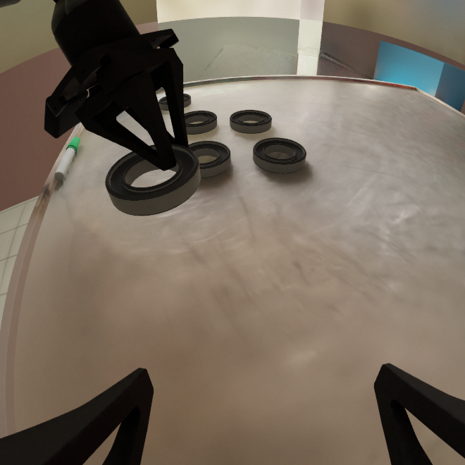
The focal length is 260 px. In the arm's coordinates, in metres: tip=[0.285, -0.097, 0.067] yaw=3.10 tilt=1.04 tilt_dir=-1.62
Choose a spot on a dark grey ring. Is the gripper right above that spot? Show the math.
Dark grey ring: pixel (277, 143)
Spot straight below the gripper: (257, 403)
Offset right in the image ≈ 0.034 m
Offset up in the image ≈ 0.321 m
Image right, in the arm's axes = (cos(yaw), sin(yaw)) = (cos(3.10), sin(3.10)) = (-0.999, 0.042)
Image up, in the arm's axes = (-sin(yaw), cos(yaw)) = (-0.042, -0.999)
Move = offset right × image right + offset up × image up = 0.034 × (-0.999, 0.042) + 0.321 × (-0.042, -0.999) = (-0.047, -0.319) m
Goal = tip + move = (0.285, -0.097) + (-0.047, -0.319) = (0.238, -0.416) m
Length of the move = √((-0.047)² + (-0.319)²) = 0.322 m
Lined up (within 0.02 m)? 0.322 ≥ 0.02, so no
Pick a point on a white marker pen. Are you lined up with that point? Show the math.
White marker pen: pixel (62, 165)
Spot straight below the gripper: (257, 403)
Offset right in the image ≈ -0.304 m
Offset up in the image ≈ 0.279 m
Image right, in the arm's axes = (cos(yaw), sin(yaw)) = (cos(3.10), sin(3.10)) = (-0.999, 0.042)
Image up, in the arm's axes = (-sin(yaw), cos(yaw)) = (-0.042, -0.999)
Move = offset right × image right + offset up × image up = -0.304 × (-0.999, 0.042) + 0.279 × (-0.042, -0.999) = (0.292, -0.291) m
Goal = tip + move = (0.285, -0.097) + (0.292, -0.291) = (0.577, -0.388) m
Length of the move = √(0.292² + (-0.291)²) = 0.412 m
Lined up (within 0.02 m)? 0.412 ≥ 0.02, so no
